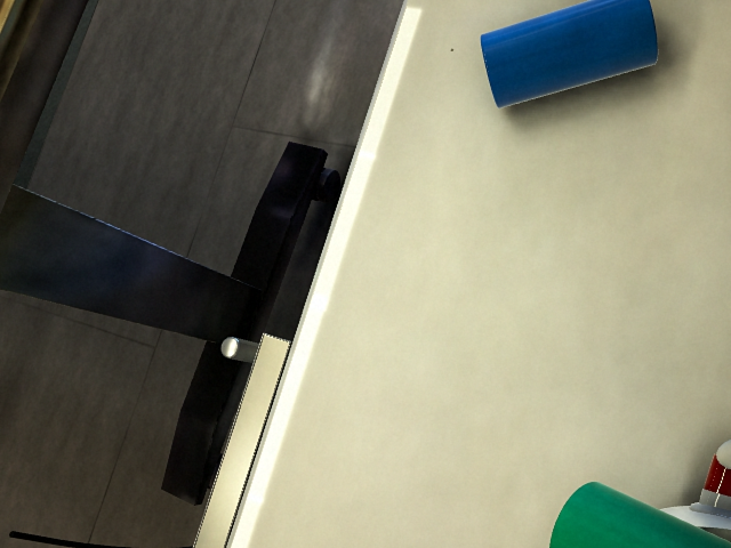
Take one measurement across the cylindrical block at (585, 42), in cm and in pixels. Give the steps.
Actual span ~ 6.0 cm
Endpoints: (486, 71), (654, 23)
Span in pixels = sqrt((654 - 486)**2 + (71 - 23)**2) = 175 px
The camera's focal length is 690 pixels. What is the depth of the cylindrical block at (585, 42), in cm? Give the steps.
Depth = focal length * actual span / span in pixels = 690 * 6.0 / 175 = 23.7 cm
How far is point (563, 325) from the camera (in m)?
0.26
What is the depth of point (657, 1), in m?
0.28
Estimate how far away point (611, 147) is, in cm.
27.0
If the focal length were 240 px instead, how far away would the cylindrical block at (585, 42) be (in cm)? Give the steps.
Depth = focal length * actual span / span in pixels = 240 * 6.0 / 175 = 8.2 cm
